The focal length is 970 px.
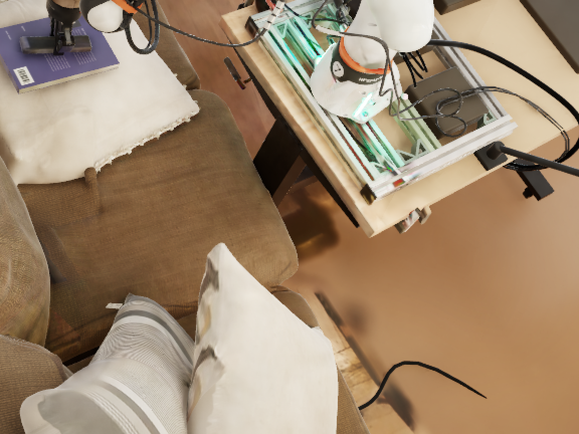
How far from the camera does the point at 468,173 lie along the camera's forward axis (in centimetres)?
221.1

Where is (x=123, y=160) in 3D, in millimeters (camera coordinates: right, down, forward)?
(-381, -130, 2219)

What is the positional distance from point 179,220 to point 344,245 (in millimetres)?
820

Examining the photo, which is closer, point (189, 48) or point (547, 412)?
point (547, 412)

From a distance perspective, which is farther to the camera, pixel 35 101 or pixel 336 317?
pixel 336 317

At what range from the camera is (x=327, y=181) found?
2140 millimetres

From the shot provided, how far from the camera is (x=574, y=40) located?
2.502 meters

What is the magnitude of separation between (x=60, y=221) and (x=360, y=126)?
2.248 ft

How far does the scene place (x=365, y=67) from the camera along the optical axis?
6.536 ft

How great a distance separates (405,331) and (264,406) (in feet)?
3.797

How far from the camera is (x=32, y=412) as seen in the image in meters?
1.414

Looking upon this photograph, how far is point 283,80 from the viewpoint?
216.1cm

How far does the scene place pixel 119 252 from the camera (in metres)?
2.119

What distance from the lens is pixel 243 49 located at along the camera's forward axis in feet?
7.130

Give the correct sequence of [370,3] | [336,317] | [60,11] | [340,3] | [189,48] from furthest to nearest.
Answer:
[189,48] > [336,317] > [340,3] > [60,11] > [370,3]

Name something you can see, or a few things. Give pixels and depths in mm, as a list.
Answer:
- cream pillow [244,360]: 1743 mm
- black remote control [34,44]: 2063 mm

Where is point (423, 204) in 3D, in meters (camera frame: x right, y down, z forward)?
(0.294, -0.028, 2.127)

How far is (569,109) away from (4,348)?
1.488 m
